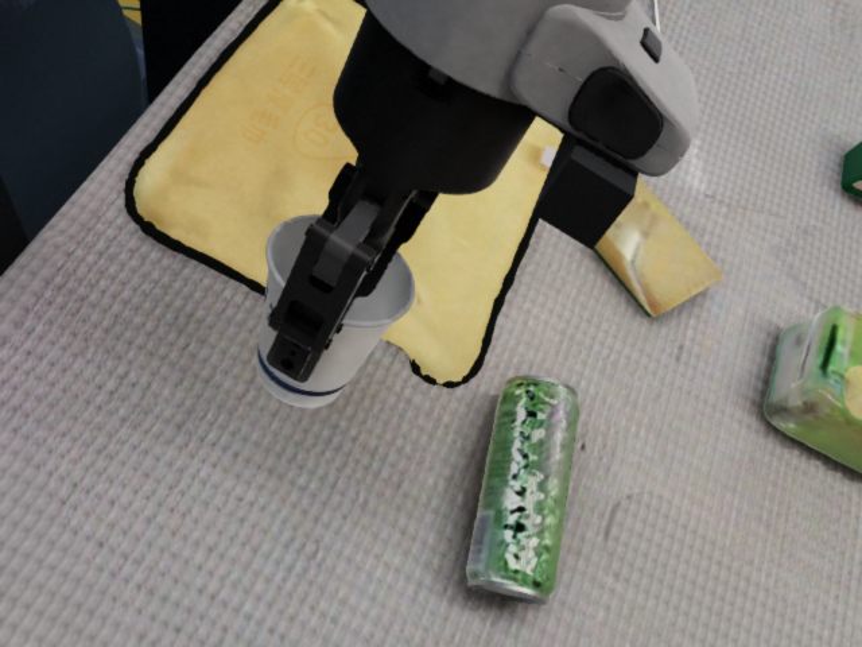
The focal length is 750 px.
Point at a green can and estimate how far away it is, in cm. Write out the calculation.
Pixel: (534, 472)
Edges: (506, 599), (548, 377)
Size in the image = sqrt((548 - 506)^2 + (599 - 377)^2) = 226 px
Real size ≈ 14.7 cm
Depth = focal length * real size / size in the image = 750 * 14.7 / 226 = 48.8 cm
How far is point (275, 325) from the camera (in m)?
0.303
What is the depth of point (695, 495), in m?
0.570
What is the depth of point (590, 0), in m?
0.233
